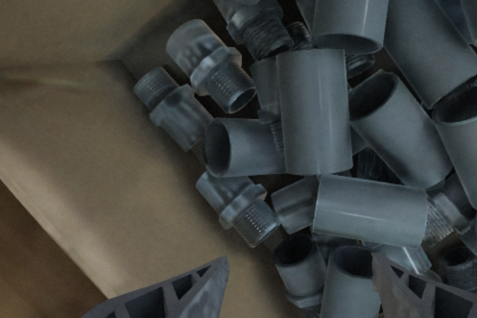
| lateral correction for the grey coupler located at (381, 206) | 3 centimeters right |
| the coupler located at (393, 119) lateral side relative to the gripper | right |
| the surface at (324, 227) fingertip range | 7 centimeters |
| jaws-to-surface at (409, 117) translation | 4 centimeters right, then 4 centimeters up, then 6 centimeters forward |
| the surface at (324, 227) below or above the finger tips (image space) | above |
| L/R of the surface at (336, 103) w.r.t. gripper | right |
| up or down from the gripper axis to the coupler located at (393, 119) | up |
